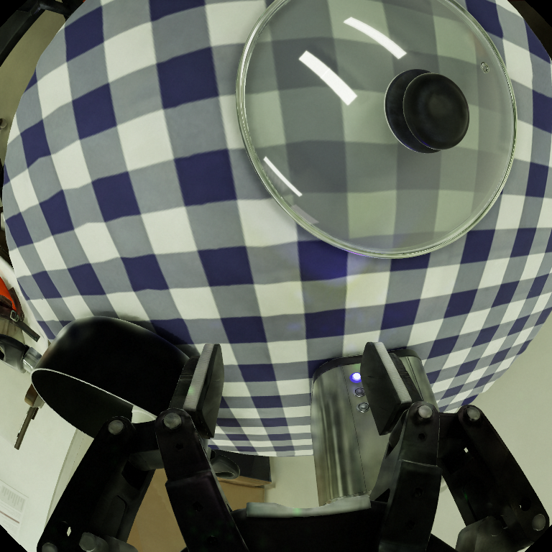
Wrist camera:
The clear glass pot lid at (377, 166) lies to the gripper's right.
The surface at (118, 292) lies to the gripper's left.
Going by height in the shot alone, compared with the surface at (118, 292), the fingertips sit lower.
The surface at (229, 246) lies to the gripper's left.
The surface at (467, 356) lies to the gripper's right.
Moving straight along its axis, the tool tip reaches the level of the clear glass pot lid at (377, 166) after 76 millimetres.
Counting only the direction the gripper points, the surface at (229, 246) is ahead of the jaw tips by 115 millimetres.
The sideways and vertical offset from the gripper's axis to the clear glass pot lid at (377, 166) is 60 millimetres right and 83 millimetres up.
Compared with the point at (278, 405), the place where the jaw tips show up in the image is higher.
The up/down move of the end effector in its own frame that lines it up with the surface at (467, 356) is 172 millimetres down.
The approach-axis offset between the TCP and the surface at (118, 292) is 123 millimetres.
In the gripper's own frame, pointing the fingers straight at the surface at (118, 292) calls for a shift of 180 millimetres left and 39 millimetres down.
